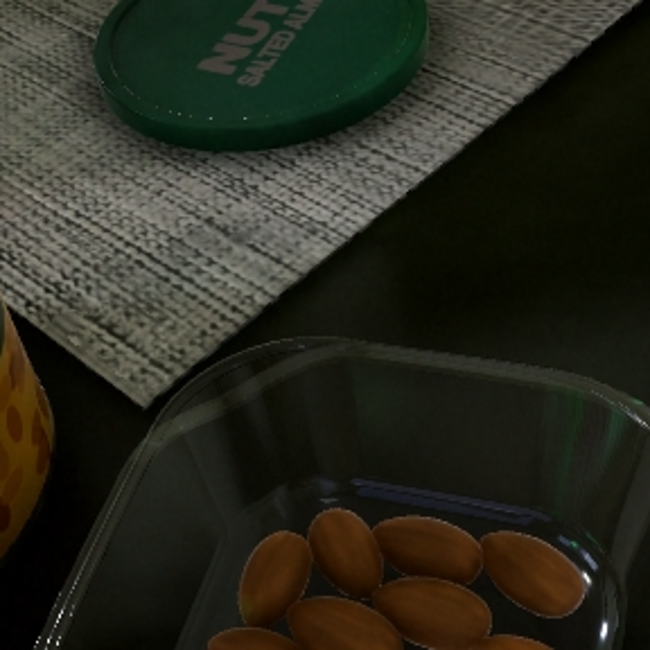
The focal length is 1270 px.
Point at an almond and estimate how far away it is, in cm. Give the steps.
Pixel: (330, 538)
Edge pixels: (318, 569), (376, 540)
Size in pixels = √((376 - 318)² + (569 - 540)²) = 65 px
Physical size ≈ 1.1 cm
Distance = focal length · physical size / size in pixels = 1270 · 1.1 / 65 = 21.5 cm
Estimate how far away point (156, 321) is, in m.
0.26
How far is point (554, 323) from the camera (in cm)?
25.2
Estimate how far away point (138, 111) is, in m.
0.30
